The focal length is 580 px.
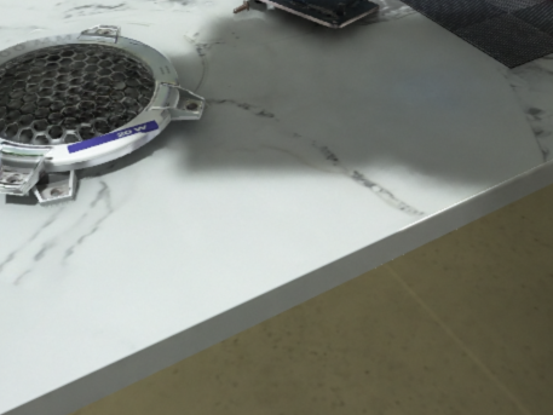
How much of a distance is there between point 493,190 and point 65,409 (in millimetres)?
194

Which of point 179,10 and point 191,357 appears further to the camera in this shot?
point 191,357

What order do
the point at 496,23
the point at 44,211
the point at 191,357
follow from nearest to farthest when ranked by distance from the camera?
1. the point at 44,211
2. the point at 496,23
3. the point at 191,357

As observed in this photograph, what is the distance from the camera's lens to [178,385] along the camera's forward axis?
3.414ft

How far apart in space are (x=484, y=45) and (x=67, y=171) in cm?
24.0

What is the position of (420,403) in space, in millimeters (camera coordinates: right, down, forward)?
(254, 347, 1033)

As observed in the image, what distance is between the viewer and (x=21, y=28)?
13.91 inches

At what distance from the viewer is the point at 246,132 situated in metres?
0.283

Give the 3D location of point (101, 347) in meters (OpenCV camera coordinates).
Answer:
(-0.060, 0.048, 0.195)

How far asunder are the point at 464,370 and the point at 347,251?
954mm

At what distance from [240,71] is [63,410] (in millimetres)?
200

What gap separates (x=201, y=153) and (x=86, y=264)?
79mm

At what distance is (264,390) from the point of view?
1.040 m

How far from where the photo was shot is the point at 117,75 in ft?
0.987

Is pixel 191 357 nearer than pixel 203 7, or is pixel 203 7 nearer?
pixel 203 7

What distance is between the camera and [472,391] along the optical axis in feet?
3.459

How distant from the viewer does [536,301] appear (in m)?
1.204

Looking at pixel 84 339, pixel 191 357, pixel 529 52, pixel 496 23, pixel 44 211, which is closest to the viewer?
pixel 84 339

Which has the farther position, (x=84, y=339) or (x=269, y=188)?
(x=269, y=188)

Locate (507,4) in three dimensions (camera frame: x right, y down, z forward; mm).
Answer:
(143, -126, 381)

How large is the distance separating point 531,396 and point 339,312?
14.56 inches

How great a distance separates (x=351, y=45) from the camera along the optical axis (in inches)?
13.52

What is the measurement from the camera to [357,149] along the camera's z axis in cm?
27.5
